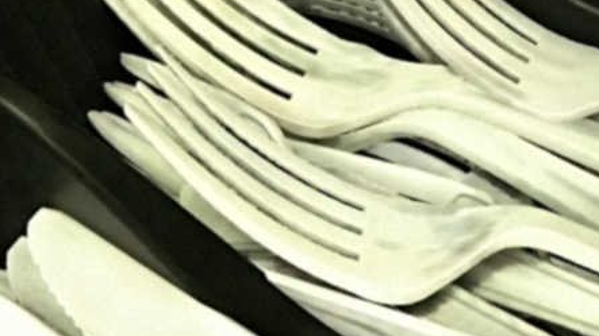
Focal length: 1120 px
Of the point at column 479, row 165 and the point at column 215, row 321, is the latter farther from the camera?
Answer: nope
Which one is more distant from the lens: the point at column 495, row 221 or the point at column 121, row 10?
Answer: the point at column 121, row 10
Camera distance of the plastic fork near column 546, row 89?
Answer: roughly 19.4 centimetres
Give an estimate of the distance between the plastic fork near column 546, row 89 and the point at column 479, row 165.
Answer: roughly 1.9 centimetres
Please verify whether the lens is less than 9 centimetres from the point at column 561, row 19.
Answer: nope
